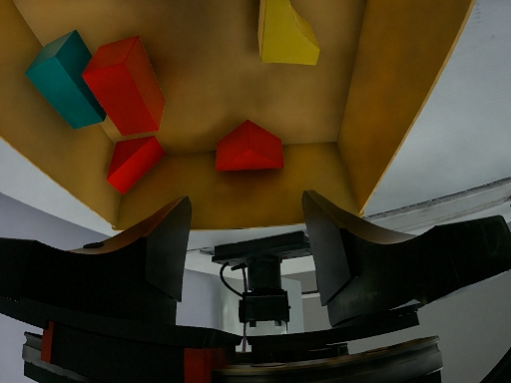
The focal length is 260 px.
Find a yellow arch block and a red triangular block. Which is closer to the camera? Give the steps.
Yellow arch block: at (284, 36), depth ≈ 9.0 cm
Red triangular block: at (256, 151), depth ≈ 16.6 cm
Depths: 9.0 < 16.6
Answer: yellow arch block
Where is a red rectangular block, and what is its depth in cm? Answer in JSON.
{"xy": [130, 110], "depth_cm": 12.1}
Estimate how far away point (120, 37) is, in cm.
10.5
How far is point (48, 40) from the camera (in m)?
0.094
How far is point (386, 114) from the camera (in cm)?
10.7
